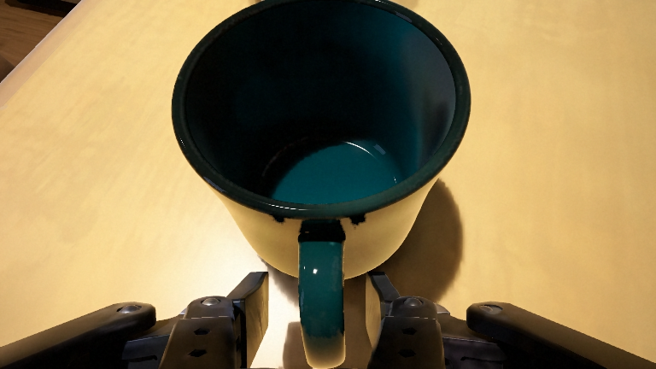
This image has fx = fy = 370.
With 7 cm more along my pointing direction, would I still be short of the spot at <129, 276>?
No
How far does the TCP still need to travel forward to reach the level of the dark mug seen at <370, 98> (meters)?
0.050 m
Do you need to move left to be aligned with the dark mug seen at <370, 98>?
No
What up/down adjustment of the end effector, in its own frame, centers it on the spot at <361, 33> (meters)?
Up 0.110 m
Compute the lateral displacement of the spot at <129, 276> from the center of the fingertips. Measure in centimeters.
Left 9.9 cm
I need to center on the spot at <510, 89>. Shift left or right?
Right
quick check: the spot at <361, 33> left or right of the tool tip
Right
